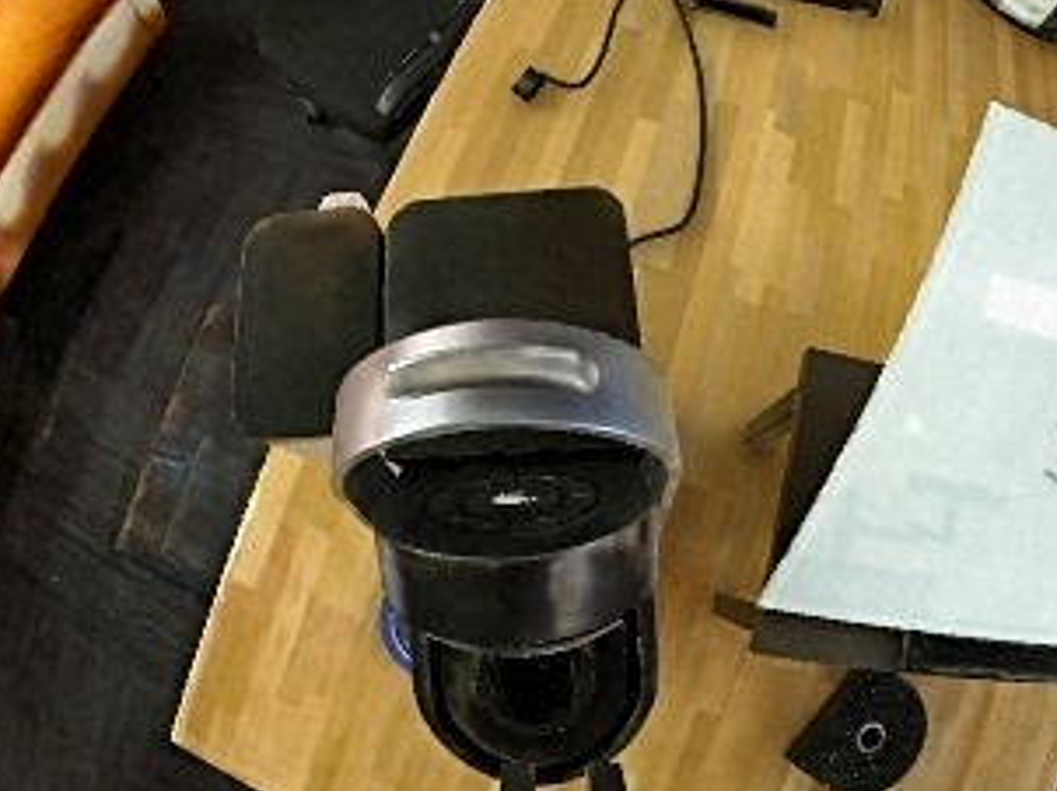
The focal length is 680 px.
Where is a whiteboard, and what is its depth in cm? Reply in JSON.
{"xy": [1016, 495], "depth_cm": 28.7}
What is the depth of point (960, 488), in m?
0.292
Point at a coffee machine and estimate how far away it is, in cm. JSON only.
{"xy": [565, 666], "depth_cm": 34.2}
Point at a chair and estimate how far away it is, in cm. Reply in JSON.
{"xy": [341, 19], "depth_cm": 110.1}
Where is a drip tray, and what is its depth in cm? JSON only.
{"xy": [852, 680], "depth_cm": 51.3}
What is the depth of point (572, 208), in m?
0.331
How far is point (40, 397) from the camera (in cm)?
143.1
